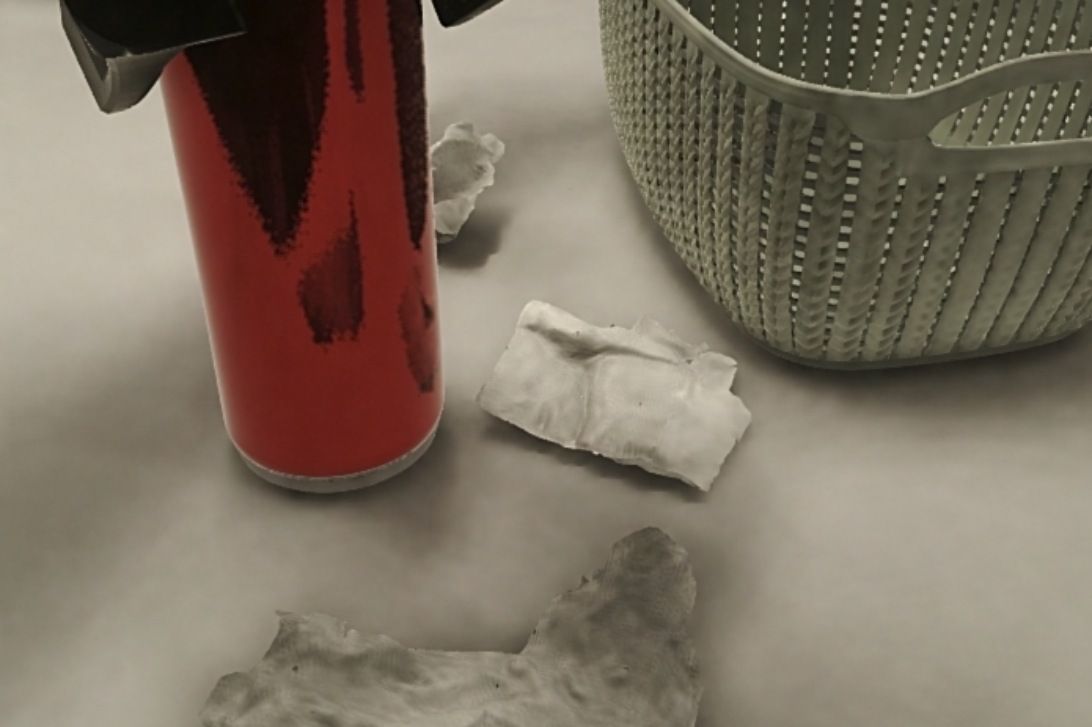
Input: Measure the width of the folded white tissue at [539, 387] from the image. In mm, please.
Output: 69 mm.
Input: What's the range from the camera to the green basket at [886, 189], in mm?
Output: 290 mm.
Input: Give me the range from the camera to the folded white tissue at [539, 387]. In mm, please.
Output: 315 mm.
